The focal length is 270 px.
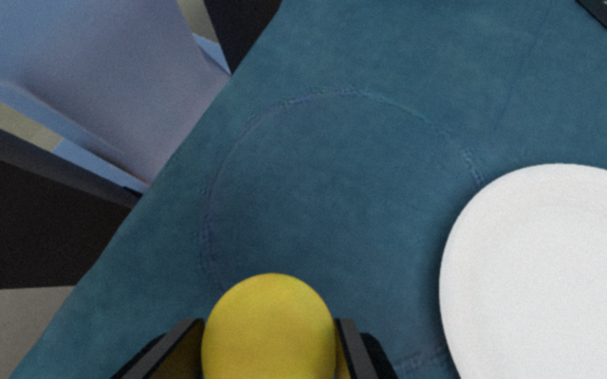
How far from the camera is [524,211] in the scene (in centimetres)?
20.6

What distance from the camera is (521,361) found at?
0.582ft

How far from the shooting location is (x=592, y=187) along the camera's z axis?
7.80 inches

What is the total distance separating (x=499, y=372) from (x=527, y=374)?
0.066ft

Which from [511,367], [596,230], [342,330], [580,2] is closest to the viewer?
[342,330]

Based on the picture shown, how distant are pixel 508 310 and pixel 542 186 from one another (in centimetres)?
9.5

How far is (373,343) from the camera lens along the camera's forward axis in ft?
0.284

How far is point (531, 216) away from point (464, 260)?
0.249 ft

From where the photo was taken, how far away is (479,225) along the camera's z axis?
0.623 ft

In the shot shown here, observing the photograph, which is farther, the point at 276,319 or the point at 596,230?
the point at 596,230

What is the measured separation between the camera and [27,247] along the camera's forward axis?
31.0 cm

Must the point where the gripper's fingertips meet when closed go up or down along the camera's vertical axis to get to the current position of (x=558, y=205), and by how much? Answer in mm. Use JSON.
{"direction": "up", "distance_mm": 45}

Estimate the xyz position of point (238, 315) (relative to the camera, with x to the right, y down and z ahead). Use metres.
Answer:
(-0.024, 0.046, 0.099)

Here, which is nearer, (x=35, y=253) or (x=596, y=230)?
(x=596, y=230)

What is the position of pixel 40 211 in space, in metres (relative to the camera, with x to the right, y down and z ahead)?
(-0.295, 0.025, 0.299)

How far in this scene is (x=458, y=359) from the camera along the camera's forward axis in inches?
6.45

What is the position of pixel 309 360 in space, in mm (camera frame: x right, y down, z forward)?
(2, 59, 92)

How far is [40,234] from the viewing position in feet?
1.031

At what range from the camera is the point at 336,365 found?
3.59 inches

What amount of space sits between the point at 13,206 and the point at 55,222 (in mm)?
55

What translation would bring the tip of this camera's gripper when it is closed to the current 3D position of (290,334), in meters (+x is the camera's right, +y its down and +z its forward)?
(0.008, -0.005, 0.001)

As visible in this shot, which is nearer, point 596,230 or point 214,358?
point 214,358

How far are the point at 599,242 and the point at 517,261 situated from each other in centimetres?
6.6

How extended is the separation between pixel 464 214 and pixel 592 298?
0.107 m

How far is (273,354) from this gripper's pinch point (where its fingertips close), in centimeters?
0.3

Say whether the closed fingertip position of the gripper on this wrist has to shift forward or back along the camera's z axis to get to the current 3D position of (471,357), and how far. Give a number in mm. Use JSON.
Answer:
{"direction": "forward", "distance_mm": 69}

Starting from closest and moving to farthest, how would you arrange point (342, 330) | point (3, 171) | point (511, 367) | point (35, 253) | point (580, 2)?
point (342, 330)
point (511, 367)
point (3, 171)
point (580, 2)
point (35, 253)
